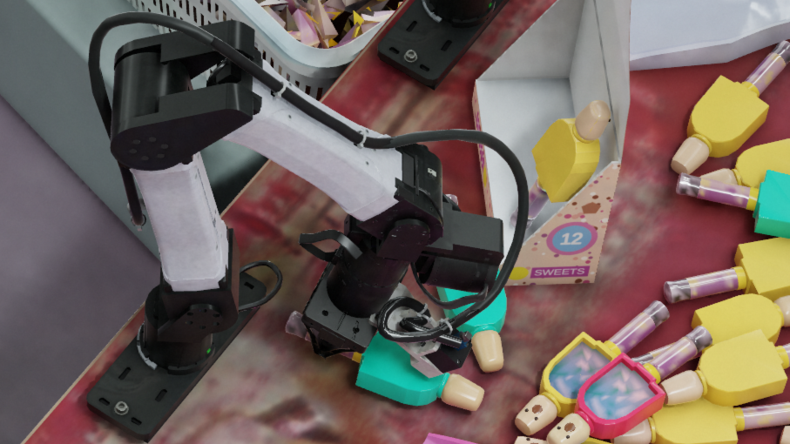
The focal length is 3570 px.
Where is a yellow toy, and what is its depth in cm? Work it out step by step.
Location: (741, 364)
Opposite edges: (718, 343), (735, 405)
Apparent size = sqrt((735 - 718)^2 + (405 - 343)^2) = 64 px
Real size: about 5.9 cm
Distance from the camera = focal length * real size / apparent size = 3570 * 5.9 / 64 = 329.1 cm
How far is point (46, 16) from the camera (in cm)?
395.2
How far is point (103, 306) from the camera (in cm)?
403.7
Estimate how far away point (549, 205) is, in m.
3.336
